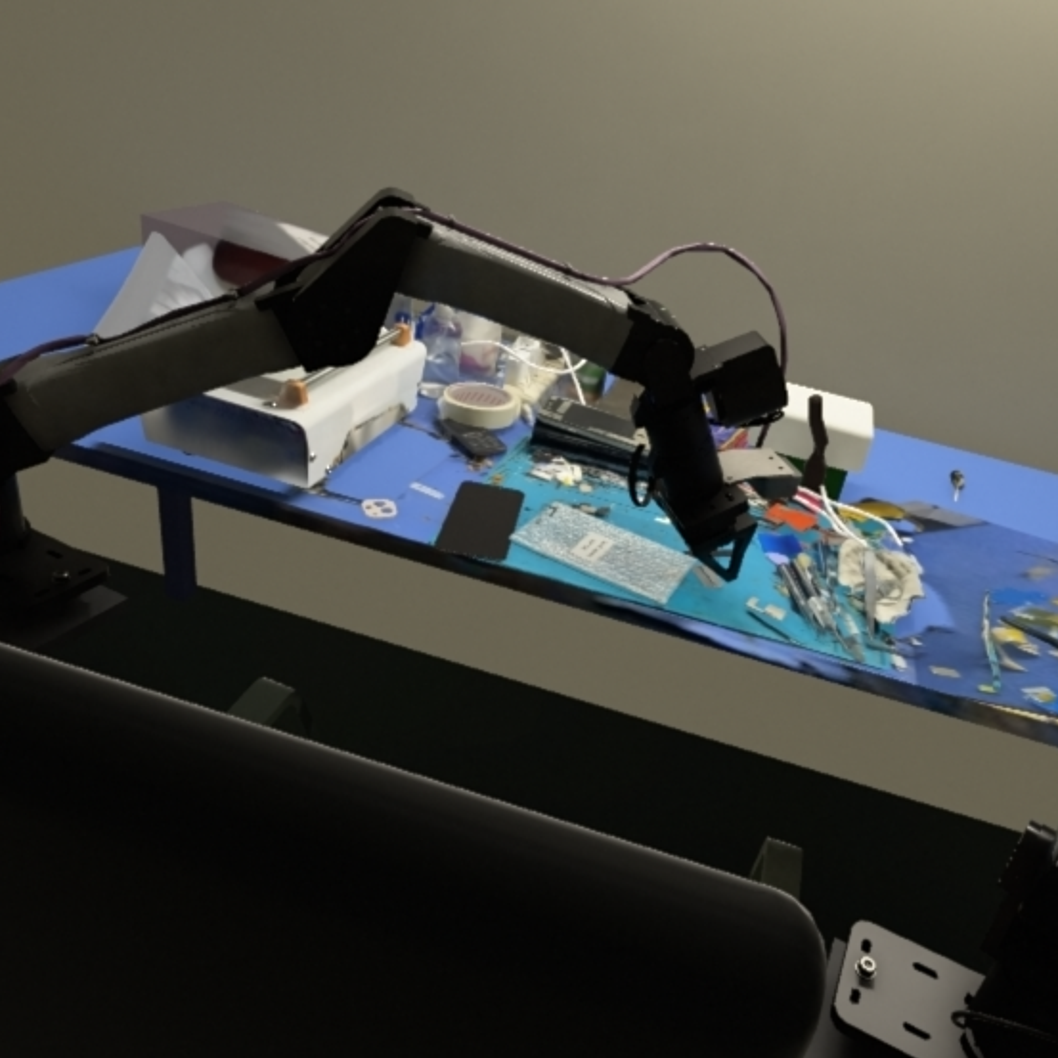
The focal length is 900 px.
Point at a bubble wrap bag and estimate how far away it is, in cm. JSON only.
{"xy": [649, 565], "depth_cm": 90.9}
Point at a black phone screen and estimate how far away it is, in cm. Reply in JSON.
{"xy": [465, 530], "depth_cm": 90.4}
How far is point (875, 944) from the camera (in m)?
0.531
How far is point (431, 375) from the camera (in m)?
1.171
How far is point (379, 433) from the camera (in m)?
1.027
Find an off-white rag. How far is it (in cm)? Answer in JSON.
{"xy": [884, 607], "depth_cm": 89.7}
